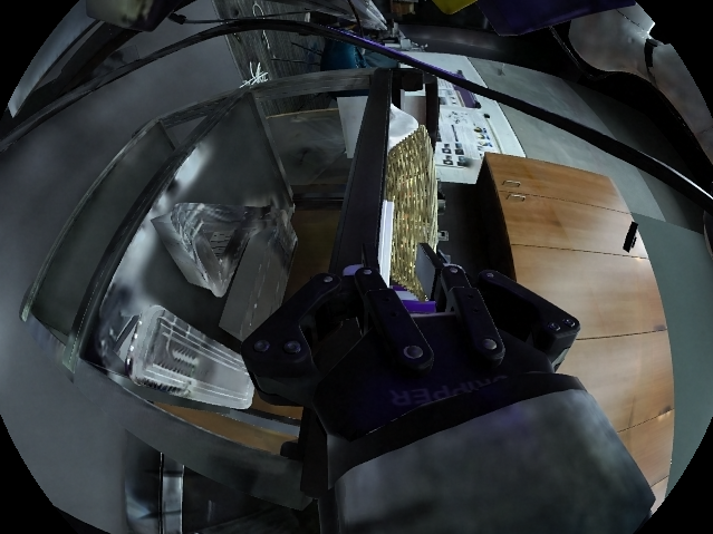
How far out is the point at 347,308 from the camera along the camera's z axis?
4.82 inches

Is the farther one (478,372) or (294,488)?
(294,488)

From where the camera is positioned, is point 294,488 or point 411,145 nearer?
point 294,488

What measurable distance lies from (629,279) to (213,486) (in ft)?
6.47

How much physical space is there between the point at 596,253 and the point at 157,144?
1.92 meters

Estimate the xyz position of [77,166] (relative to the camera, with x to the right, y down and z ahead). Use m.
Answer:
(-0.769, -0.277, 0.401)

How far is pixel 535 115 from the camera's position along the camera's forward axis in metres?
0.06

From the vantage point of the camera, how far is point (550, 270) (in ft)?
3.27

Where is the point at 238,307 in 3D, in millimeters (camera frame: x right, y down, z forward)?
(-241, 82, 502)

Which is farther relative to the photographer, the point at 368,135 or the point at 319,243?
the point at 319,243

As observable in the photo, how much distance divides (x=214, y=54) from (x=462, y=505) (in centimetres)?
147.4

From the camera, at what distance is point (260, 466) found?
124mm

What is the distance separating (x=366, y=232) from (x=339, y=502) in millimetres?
186

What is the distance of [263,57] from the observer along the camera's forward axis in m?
1.24

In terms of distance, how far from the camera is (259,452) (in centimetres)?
13.0

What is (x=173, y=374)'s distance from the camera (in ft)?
0.85

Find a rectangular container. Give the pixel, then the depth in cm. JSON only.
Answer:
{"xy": [151, 360], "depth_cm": 22.5}

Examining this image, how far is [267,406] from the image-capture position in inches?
24.35
